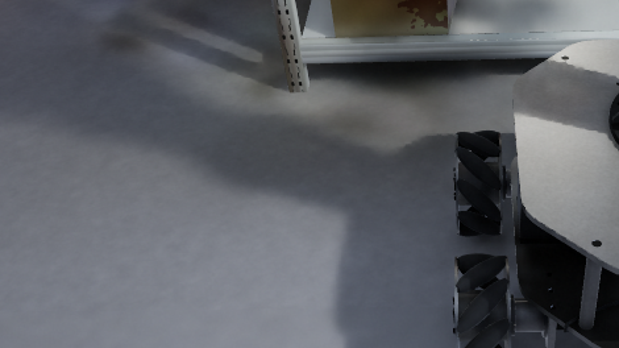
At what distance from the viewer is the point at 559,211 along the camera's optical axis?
3.398 feet

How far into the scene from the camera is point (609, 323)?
1077 millimetres

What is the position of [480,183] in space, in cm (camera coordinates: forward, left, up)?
(137.7, -28.8, -1.6)

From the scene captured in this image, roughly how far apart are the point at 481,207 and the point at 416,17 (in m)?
0.587

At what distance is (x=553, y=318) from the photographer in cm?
110.6

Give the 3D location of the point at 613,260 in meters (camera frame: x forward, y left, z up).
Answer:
(0.958, -0.367, -0.104)

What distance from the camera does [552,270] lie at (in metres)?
1.166

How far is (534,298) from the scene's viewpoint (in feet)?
3.712

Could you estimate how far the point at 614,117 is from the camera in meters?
1.138

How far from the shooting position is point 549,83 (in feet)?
4.110

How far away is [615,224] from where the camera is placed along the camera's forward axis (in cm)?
100.2

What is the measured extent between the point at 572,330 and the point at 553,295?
0.063m

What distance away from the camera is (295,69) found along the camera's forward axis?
73.26 inches

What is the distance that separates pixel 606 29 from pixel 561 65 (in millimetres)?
514

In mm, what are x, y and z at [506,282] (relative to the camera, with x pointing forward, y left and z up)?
(1116, -272, -150)
